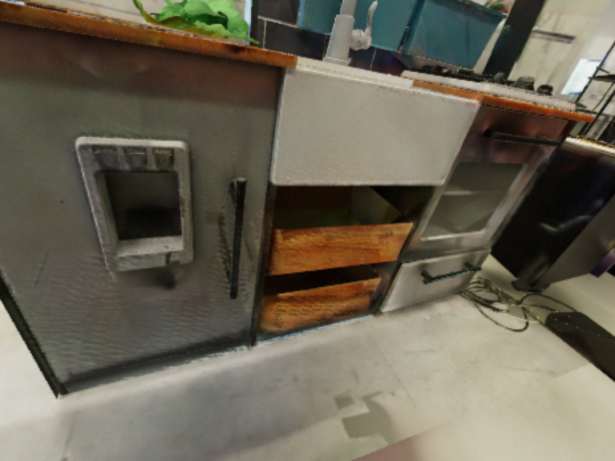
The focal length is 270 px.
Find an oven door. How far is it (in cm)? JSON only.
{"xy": [501, 149], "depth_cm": 56.5}
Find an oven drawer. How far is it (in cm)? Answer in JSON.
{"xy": [417, 287], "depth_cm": 71.1}
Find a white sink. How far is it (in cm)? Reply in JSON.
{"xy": [319, 108], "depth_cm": 34.9}
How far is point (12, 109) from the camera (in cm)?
25.1
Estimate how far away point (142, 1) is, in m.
0.411
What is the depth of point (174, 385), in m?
0.514
